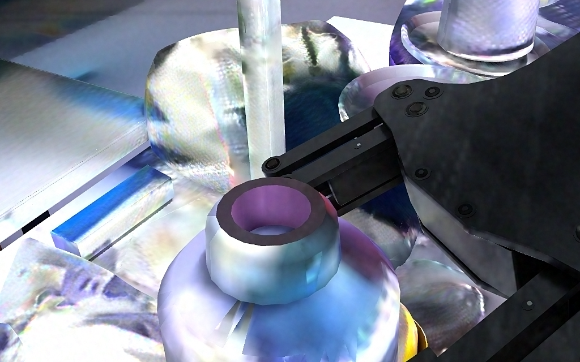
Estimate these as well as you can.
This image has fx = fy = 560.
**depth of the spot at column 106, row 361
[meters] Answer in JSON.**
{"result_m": 0.524}

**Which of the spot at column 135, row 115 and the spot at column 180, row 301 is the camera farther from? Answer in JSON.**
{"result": "spot at column 135, row 115"}

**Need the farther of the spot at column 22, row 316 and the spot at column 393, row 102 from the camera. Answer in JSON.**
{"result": "spot at column 22, row 316"}

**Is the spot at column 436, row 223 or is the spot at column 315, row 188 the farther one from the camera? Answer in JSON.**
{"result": "spot at column 315, row 188"}

